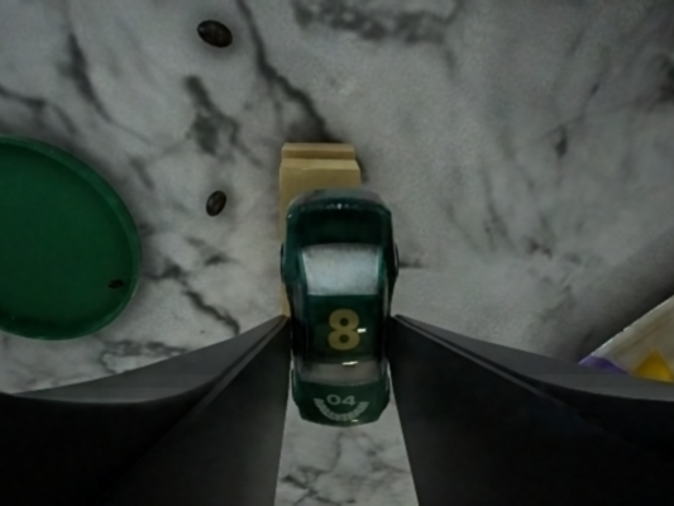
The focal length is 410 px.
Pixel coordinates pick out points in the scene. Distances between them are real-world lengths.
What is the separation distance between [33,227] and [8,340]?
2.56 inches

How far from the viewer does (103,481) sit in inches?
0.80

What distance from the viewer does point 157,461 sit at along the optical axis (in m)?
0.024

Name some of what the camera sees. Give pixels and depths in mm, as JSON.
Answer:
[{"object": "green lid", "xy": [46, 252], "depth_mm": 160}, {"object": "dark green toy car", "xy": [352, 261], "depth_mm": 90}, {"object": "tan wooden block", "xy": [287, 151], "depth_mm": 137}, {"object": "coffee bean", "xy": [213, 32], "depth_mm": 129}]

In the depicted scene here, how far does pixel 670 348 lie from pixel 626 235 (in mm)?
48

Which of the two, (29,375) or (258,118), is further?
(29,375)

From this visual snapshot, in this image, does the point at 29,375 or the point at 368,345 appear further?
the point at 29,375

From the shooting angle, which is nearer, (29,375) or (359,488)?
(29,375)

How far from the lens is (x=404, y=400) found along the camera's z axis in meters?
0.089

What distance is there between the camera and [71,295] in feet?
0.555

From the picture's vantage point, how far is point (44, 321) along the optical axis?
17.5 cm

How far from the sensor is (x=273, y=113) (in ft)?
0.480

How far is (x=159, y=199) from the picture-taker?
157mm

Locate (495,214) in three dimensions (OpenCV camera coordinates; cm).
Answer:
(6.3, -1.6, 16.7)

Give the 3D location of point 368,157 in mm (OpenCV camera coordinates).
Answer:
(12, -36, 155)

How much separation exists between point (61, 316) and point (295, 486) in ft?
0.503

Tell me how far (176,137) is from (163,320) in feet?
0.270

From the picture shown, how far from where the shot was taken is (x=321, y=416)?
0.116 m
